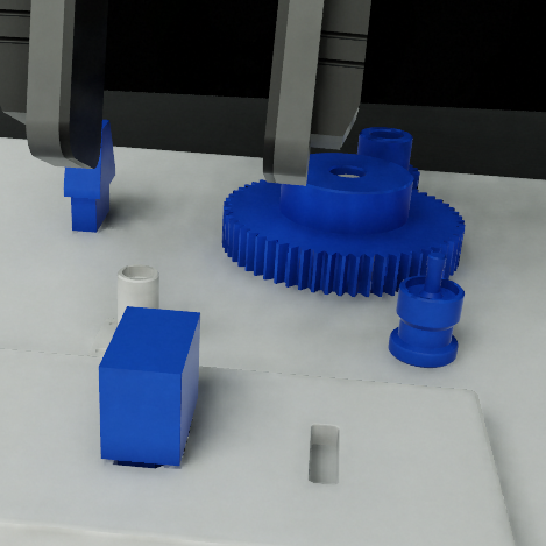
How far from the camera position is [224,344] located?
19.9cm

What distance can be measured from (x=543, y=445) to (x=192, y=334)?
0.069 m

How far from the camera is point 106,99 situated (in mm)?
410

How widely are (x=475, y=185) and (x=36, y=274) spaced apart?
0.150 meters

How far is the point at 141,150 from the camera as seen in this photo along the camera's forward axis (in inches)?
12.72

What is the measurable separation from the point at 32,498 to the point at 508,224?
0.602 feet

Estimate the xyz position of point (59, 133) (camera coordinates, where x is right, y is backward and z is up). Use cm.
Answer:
(-3.2, -14.6, 2.1)

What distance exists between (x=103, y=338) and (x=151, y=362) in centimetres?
5.8

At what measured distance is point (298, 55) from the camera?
0.473ft

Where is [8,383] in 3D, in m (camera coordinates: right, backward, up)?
(-0.046, -0.163, -0.019)

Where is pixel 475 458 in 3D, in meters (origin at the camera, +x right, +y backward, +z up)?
(0.032, -0.151, -0.030)

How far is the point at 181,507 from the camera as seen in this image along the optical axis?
5.29 inches

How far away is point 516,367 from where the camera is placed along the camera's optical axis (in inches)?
7.80

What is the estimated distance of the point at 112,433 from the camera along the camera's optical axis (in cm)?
14.1

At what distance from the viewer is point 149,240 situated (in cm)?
25.0

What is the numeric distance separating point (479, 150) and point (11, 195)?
184mm

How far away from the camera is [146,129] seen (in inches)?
14.60
